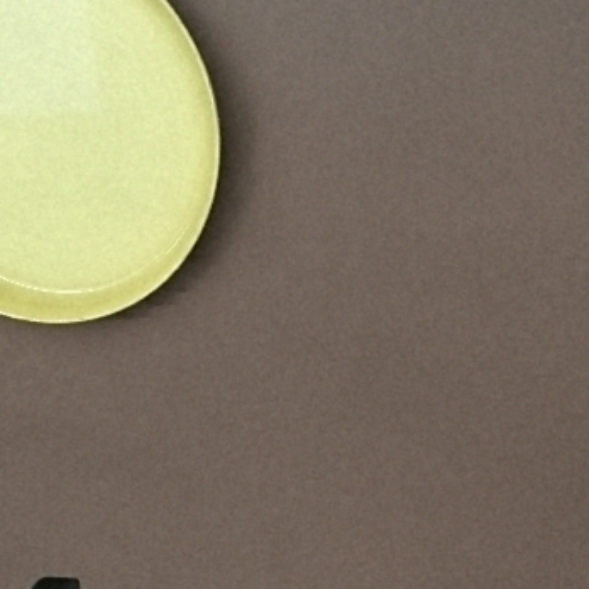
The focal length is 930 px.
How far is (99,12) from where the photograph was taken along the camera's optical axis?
0.436 meters

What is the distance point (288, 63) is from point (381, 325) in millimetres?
130

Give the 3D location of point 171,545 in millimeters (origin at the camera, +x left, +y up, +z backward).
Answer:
(66, -137, -513)

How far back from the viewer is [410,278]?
0.438 meters

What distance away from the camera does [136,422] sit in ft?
1.629

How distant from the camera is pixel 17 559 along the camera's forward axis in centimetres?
54.0

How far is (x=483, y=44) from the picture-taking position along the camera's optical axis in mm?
401

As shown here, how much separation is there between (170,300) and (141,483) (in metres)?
0.106

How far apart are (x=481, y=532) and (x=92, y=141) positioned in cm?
27.3

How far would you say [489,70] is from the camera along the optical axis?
1.321ft

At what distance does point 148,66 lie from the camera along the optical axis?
0.438 m

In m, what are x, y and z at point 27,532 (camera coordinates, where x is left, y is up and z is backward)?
(0.147, -0.133, -0.533)

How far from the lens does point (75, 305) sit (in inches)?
18.72
